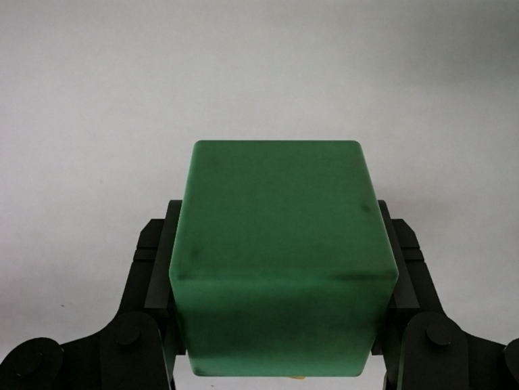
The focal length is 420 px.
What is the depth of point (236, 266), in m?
0.09
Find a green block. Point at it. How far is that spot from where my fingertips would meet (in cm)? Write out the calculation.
Where the fingertips would meet: pixel (275, 231), depth ≈ 12.4 cm
Green block: pixel (314, 246), depth ≈ 8.9 cm
Ahead = object depth - fingertip depth = 8.9 - 12.4 = -3.5 cm
Right of the fingertips ≈ 0.7 cm
Down from the fingertips ≈ 0.0 cm
Straight-line distance = √(ahead² + right² + down²) = √((-3.5)² + 0.7² + 0.0²) = 3.6 cm
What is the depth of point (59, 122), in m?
0.23
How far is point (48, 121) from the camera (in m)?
0.23
